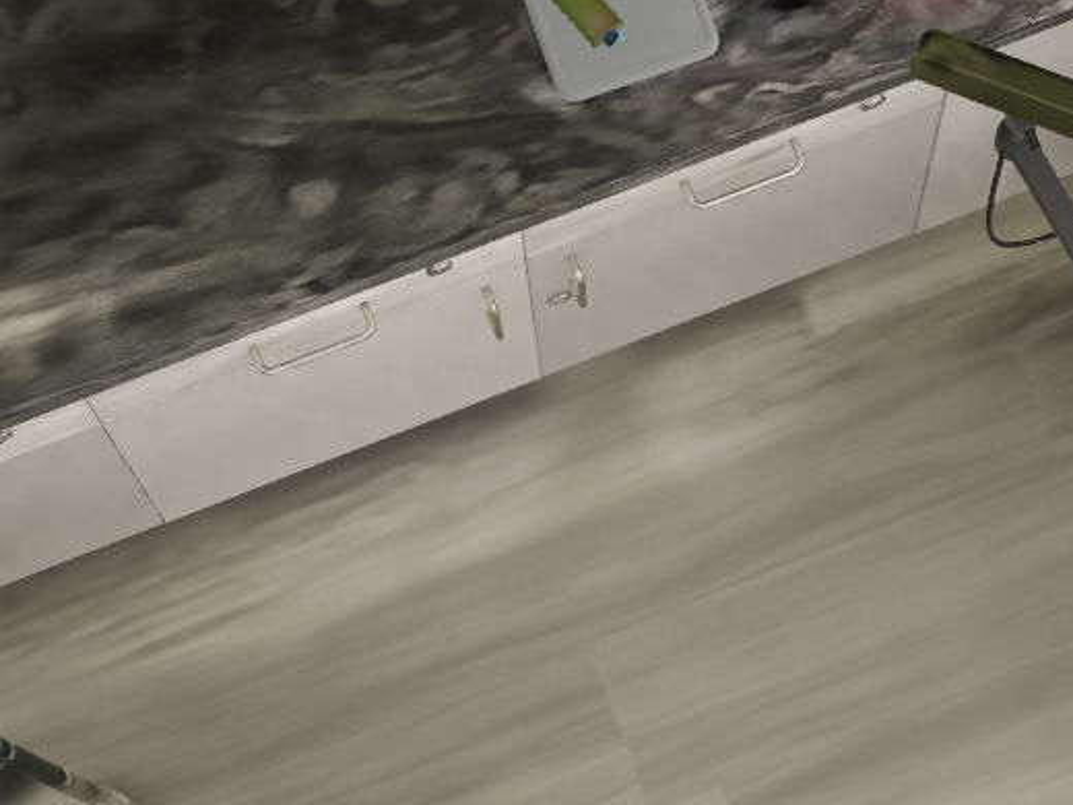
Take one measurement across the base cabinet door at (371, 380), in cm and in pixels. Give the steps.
True span ≈ 39.5 cm
Endpoints: (134, 472), (532, 319)
Span in the image = √((532 − 134)² + (472 − 319)²) = 426 px
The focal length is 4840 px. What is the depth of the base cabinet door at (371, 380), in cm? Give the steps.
Depth = focal length × true span ÷ span in the image = 4840 × 39.5 ÷ 426 = 448.8 cm
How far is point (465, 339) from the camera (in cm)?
448.8
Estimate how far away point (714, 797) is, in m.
4.84
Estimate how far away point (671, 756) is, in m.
4.85
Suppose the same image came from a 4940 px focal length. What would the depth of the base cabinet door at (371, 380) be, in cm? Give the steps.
Depth = focal length × true span ÷ span in the image = 4940 × 39.5 ÷ 426 = 458.1 cm
